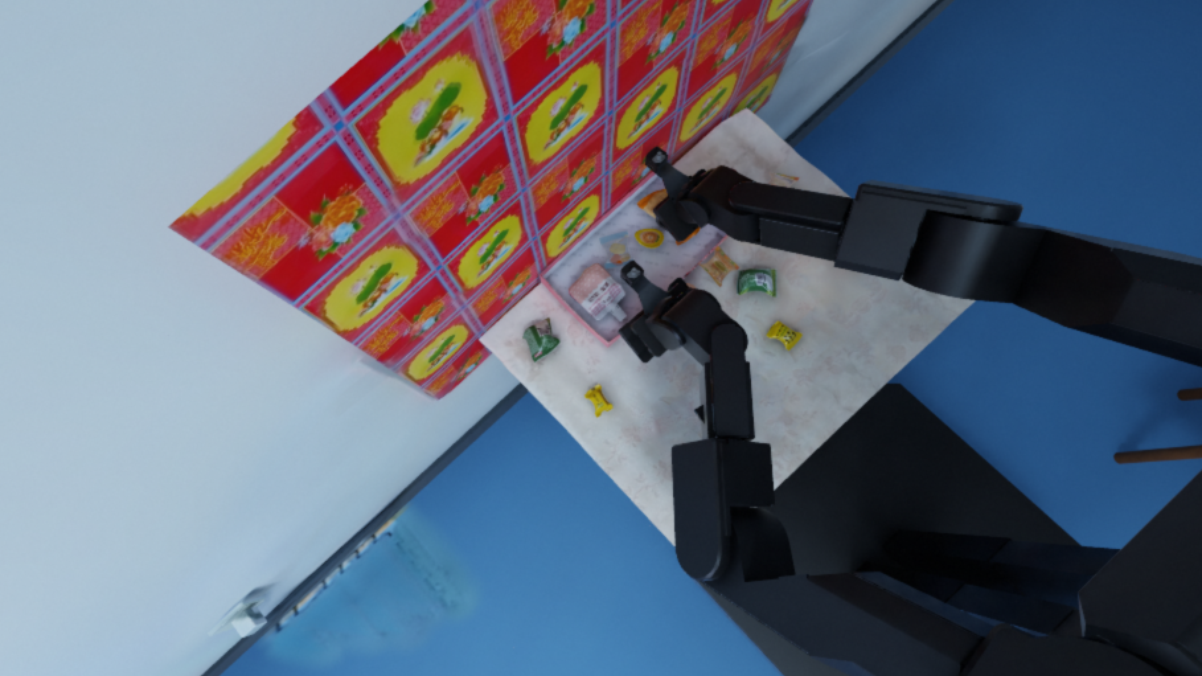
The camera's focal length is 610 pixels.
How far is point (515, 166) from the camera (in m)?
0.720
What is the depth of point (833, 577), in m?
0.602
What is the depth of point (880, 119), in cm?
167.1
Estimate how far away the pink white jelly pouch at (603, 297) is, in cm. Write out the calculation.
Real size ≈ 8.9 cm
Edge pixels: (580, 275), (618, 311)
Apparent size = sqrt((618 - 580)^2 + (311 - 275)^2) = 52 px
Distance from the camera = focal length * real size / apparent size = 610 * 8.9 / 52 = 104.4 cm
